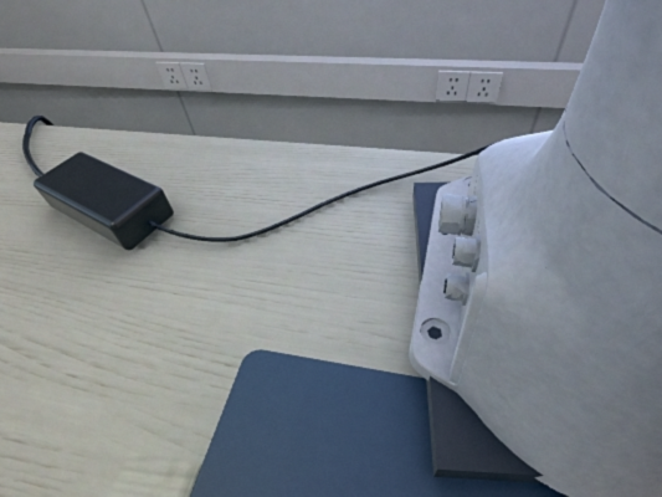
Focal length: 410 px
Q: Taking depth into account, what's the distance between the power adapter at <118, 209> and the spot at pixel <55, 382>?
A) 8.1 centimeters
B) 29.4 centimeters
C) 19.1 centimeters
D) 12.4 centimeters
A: D
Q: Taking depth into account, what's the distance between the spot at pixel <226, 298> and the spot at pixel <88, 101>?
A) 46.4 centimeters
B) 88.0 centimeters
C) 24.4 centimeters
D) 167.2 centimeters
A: D
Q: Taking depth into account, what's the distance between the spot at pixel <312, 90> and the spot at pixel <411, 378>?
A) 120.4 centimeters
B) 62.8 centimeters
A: A
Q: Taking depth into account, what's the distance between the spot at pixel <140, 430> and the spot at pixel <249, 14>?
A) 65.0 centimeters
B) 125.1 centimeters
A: B
